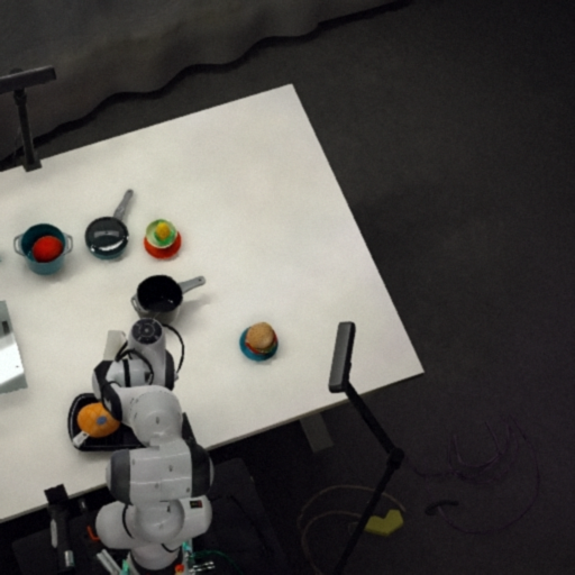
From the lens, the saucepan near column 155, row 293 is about 14.6ft away.
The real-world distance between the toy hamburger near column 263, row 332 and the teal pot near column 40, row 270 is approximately 1.9ft.
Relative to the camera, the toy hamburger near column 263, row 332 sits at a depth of 14.2ft.
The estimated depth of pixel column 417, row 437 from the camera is 16.9ft.
